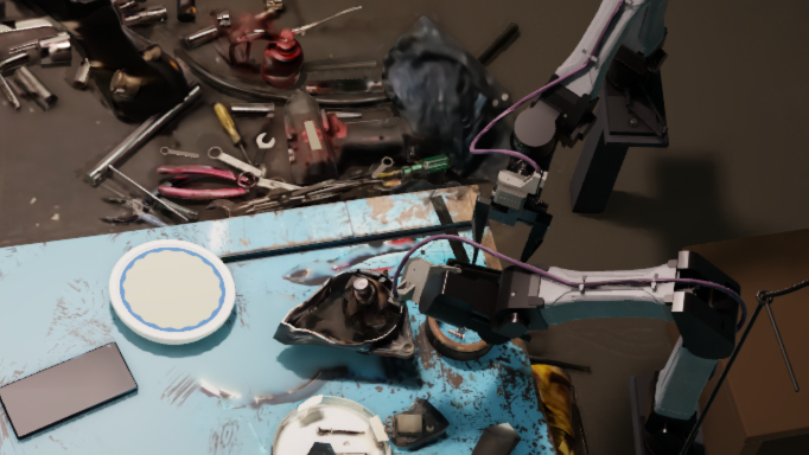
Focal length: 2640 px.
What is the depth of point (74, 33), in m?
4.379
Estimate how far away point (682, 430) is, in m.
3.618
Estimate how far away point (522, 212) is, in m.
3.663
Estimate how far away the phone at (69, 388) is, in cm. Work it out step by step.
Physical size ≈ 18.3 cm
Endpoints: (6, 415), (126, 364)
Apparent size = sqrt((126 - 6)^2 + (415 - 364)^2) = 130 px
Depth = focal length * physical size / apparent size = 2640 * 18.3 / 130 = 371.6 cm
